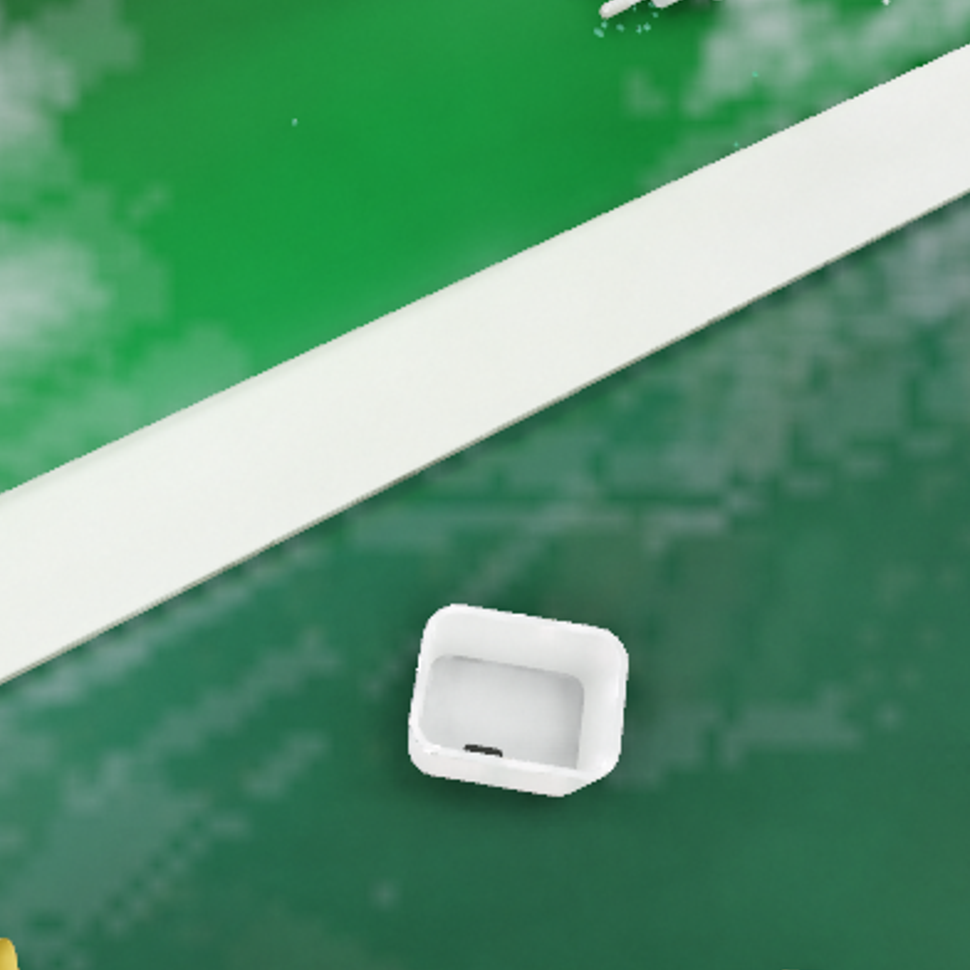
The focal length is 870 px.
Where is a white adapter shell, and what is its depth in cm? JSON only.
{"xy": [498, 708], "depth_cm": 19.0}
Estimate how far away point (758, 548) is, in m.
0.207
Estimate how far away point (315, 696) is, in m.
0.192
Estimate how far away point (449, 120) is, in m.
0.255
